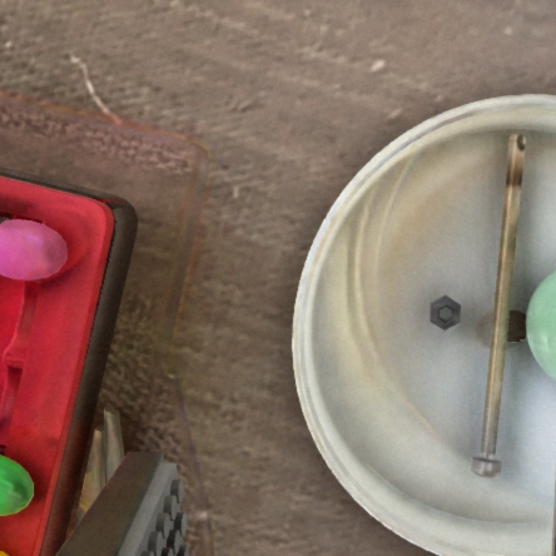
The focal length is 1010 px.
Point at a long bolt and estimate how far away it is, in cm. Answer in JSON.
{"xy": [507, 239], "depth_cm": 21.4}
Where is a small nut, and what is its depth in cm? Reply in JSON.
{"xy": [446, 302], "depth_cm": 21.3}
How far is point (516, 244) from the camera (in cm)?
22.0
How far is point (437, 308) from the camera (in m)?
0.213
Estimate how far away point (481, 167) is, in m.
0.219
